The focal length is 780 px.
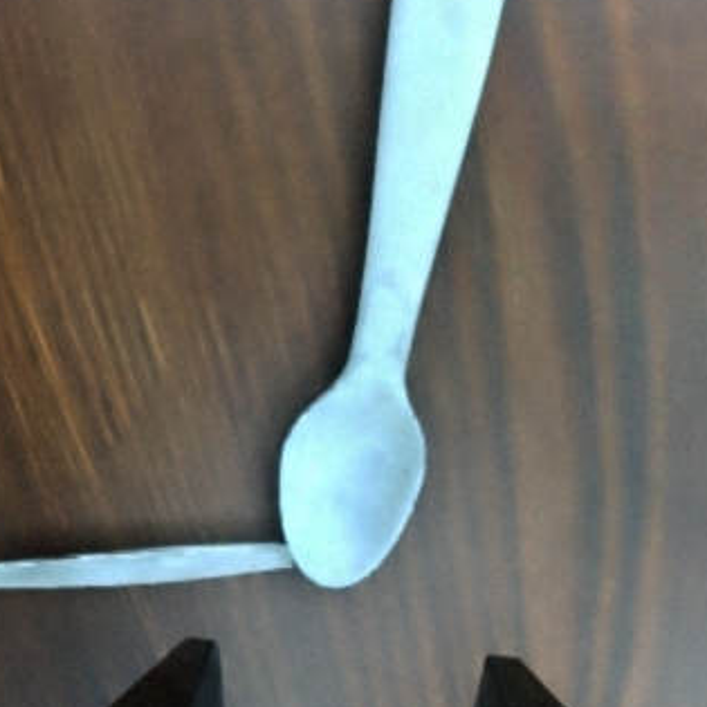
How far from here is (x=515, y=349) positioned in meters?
0.178

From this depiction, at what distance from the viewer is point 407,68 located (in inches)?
5.69

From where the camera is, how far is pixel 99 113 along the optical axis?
0.507ft

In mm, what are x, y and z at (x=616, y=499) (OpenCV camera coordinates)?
(70, 38, 195)

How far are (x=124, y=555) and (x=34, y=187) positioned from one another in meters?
0.094

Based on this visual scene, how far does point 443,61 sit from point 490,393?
78 millimetres

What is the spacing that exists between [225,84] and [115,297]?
5.4 centimetres

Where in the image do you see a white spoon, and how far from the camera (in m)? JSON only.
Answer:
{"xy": [447, 52], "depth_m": 0.144}

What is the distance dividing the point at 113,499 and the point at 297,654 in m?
0.070

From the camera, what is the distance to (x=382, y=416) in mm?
175

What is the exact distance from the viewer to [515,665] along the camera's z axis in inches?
3.38

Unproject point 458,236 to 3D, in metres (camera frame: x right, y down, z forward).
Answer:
(0.023, -0.026, 0.168)

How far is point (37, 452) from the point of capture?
7.23 inches

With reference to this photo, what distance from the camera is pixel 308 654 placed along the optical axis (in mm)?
211

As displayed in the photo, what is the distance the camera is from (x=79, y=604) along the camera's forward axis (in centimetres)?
20.2
